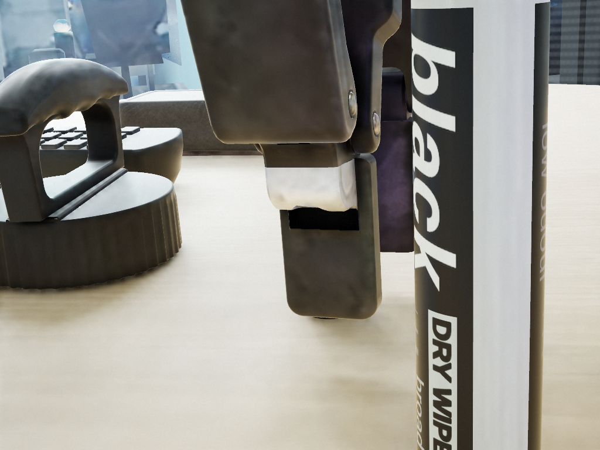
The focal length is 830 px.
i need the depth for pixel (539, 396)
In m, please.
0.113 metres.

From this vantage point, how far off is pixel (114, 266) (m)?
0.256 metres from the camera.

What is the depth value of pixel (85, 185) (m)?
I'd estimate 0.275 metres.

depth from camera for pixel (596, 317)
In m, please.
I'd say 0.211 metres.

